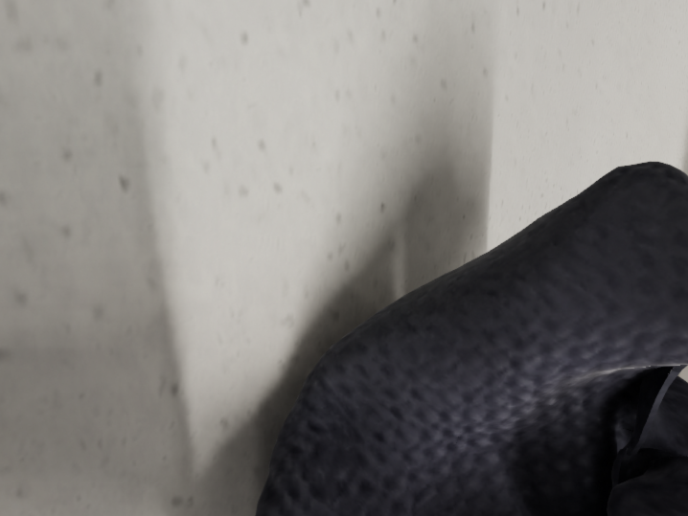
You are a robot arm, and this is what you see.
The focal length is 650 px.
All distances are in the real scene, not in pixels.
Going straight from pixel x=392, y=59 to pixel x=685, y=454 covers 12 centimetres.
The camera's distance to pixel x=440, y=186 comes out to 22 centimetres.
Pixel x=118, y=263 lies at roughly 13 centimetres from the camera.
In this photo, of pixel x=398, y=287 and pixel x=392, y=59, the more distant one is pixel x=398, y=287.
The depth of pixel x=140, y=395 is 14 centimetres.
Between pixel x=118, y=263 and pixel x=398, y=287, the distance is 10 centimetres.
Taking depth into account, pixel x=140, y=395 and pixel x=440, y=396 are 7 centimetres apart.
